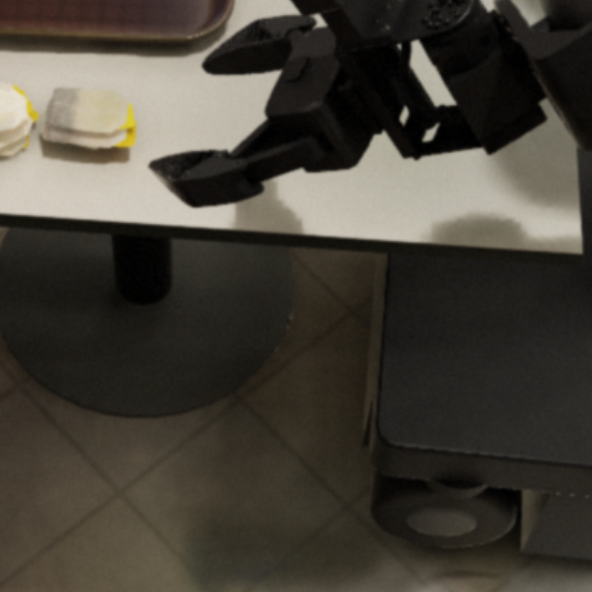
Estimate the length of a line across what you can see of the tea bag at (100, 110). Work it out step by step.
True span ≈ 6.3 cm
Edges: (50, 107), (132, 113)
Span in pixels = √((132 − 50)² + (113 − 107)²) = 82 px
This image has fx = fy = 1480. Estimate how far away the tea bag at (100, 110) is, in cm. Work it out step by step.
Distance = focal length × true span / span in pixels = 1480 × 6.3 / 82 = 113.7 cm
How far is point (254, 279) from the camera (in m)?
1.963
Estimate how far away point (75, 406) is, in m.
1.876
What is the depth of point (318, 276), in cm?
198.5
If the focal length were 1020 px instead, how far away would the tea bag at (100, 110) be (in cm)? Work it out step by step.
Distance = focal length × true span / span in pixels = 1020 × 6.3 / 82 = 78.4 cm
